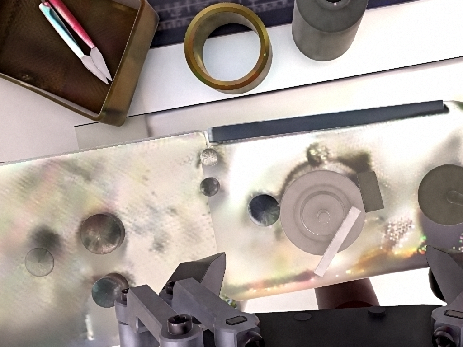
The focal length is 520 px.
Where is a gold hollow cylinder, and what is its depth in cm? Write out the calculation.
Location: (260, 72)
Edge pixels: (213, 5), (242, 93)
Apparent size = √((242 − 213)² + (93 − 5)²) = 93 px
True size ≈ 8.2 cm
Depth = focal length × true size ÷ apparent size = 520 × 8.2 ÷ 93 = 45.8 cm
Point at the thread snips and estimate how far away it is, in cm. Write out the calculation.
Location: (96, 61)
Edge pixels: (68, 45), (85, 31)
Apparent size = √((85 − 68)² + (45 − 31)²) = 22 px
True size ≈ 2.1 cm
Depth = focal length × true size ÷ apparent size = 520 × 2.1 ÷ 22 = 49.6 cm
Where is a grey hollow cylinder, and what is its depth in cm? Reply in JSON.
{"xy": [320, 21], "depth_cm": 37.3}
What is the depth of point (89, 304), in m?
0.302
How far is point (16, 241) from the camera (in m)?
0.300
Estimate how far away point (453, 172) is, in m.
0.282
